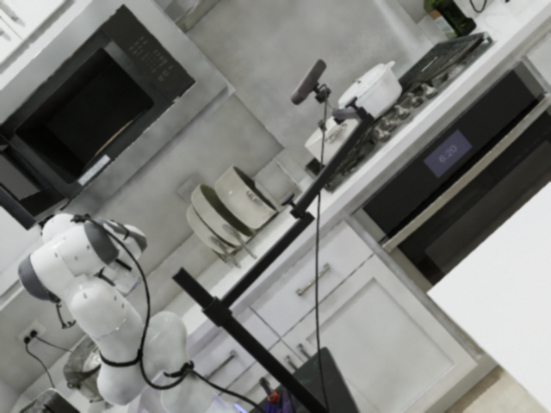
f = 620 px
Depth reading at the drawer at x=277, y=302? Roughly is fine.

214 cm

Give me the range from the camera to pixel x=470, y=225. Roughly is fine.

214 cm

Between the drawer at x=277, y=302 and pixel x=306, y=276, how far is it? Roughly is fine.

14 cm

